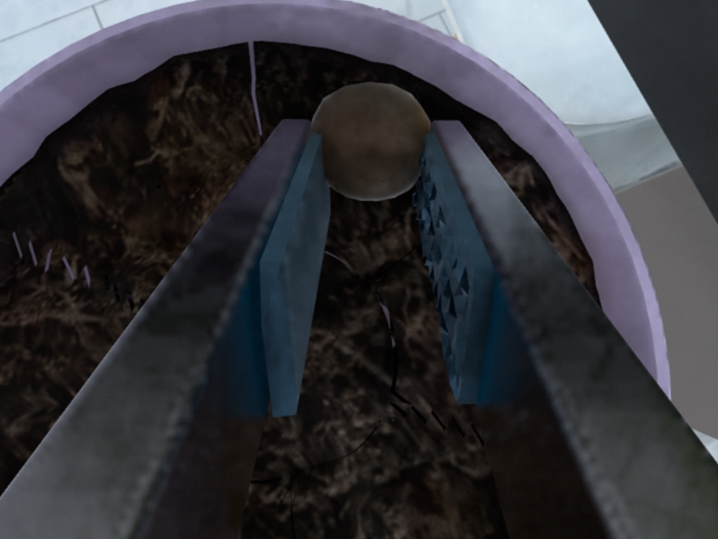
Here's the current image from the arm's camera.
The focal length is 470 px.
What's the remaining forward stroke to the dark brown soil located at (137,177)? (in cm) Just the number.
1.6
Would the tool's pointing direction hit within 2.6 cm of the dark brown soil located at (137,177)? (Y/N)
N
